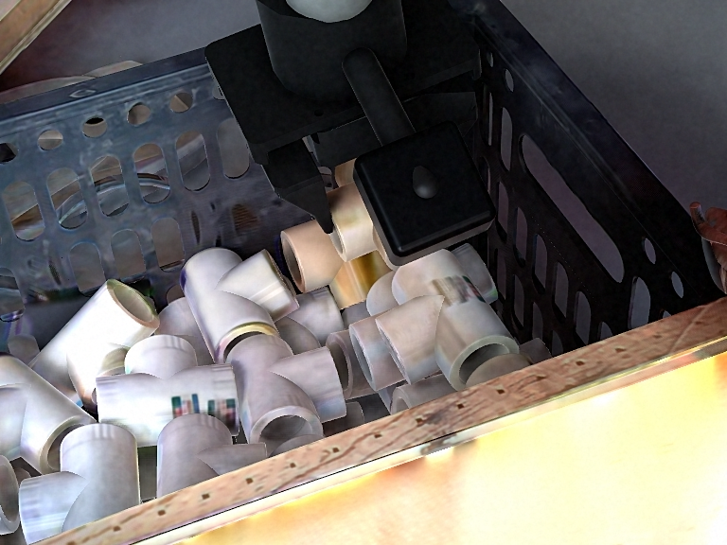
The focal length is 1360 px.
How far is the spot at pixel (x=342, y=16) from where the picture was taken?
50.9cm.
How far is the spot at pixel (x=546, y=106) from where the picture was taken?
57.9cm.
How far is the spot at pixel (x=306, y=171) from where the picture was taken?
56.6cm.
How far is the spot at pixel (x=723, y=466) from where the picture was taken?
47.5cm.
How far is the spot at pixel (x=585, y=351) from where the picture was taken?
43.2cm.
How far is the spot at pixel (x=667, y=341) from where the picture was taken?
43.2cm.
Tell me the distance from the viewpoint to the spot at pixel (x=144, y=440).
60.7cm.
